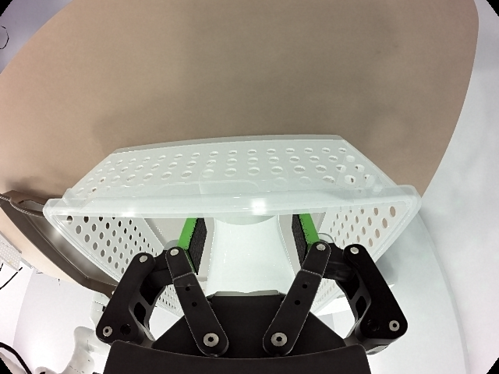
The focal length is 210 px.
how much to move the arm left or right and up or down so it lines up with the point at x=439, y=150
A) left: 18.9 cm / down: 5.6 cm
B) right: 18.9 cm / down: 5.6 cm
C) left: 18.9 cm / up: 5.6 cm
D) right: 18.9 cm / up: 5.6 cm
D) right: 18.9 cm / up: 5.6 cm
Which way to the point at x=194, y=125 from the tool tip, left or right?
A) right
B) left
B) left
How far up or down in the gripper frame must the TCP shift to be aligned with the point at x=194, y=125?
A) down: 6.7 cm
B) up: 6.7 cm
B) up: 6.7 cm
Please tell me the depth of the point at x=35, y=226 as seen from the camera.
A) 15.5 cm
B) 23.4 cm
B) 23.4 cm
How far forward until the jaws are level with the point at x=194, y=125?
1.0 cm
